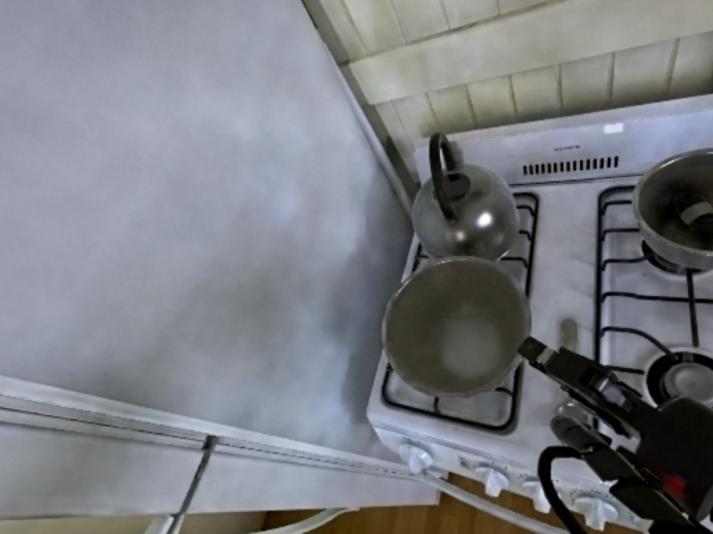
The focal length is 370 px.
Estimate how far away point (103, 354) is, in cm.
36.3
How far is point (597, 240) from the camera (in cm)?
64.0
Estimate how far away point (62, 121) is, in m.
0.327
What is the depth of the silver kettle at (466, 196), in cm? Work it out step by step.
Real size ≈ 16.5 cm
Edge pixels: (416, 195), (513, 198)
Size in the image = √((513 − 416)² + (198 − 195)²) = 97 px
Distance from the camera = focal length × real size / size in the image = 370 × 16.5 / 97 = 62.9 cm
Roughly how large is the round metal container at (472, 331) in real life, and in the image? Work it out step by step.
Real size ≈ 21.3 cm
Edge pixels: (382, 327), (531, 327)
Size in the image = 531 − 382 = 149 px
